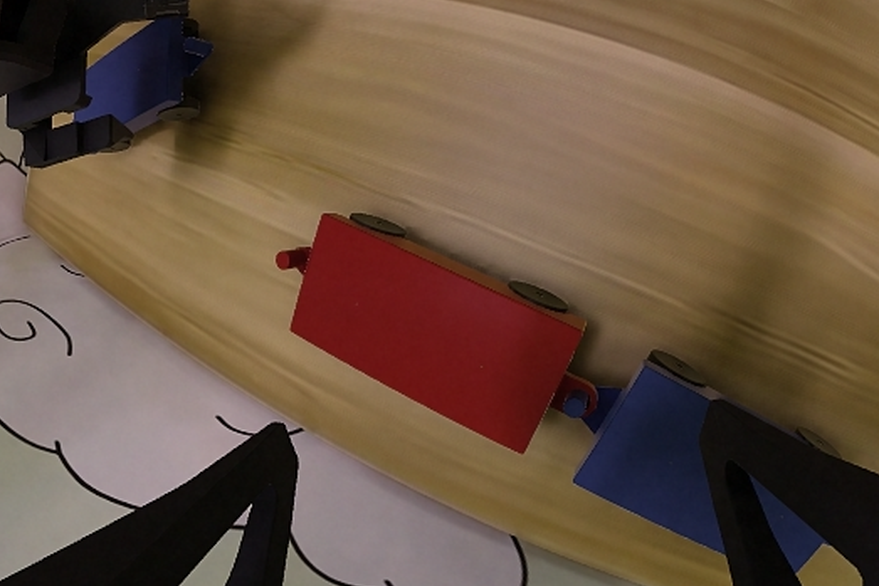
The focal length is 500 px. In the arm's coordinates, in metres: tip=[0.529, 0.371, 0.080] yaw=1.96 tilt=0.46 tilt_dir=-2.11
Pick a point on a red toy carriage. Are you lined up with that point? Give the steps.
Red toy carriage: pixel (410, 328)
Where the gripper would land: (574, 305)
Gap right in the image ≈ -0.077 m
Gap up in the image ≈ -0.004 m
Image right, in the arm's axes = (cos(yaw), sin(yaw)) = (cos(1.96), sin(1.96)) = (-0.379, 0.925)
Image up, in the arm's axes = (-sin(yaw), cos(yaw)) = (-0.925, -0.379)
Move = gap right · image right + gap up · image up = -0.077 · (-0.379, 0.925) + (-0.004) · (-0.925, -0.379) = (0.033, -0.070) m
Goal = tip + move = (0.529, 0.371) + (0.033, -0.070) = (0.562, 0.301) m
Length of the move = √(0.033² + (-0.070)²) = 0.077 m
Lined up (within 0.02 m)? 0.077 ≥ 0.02, so no
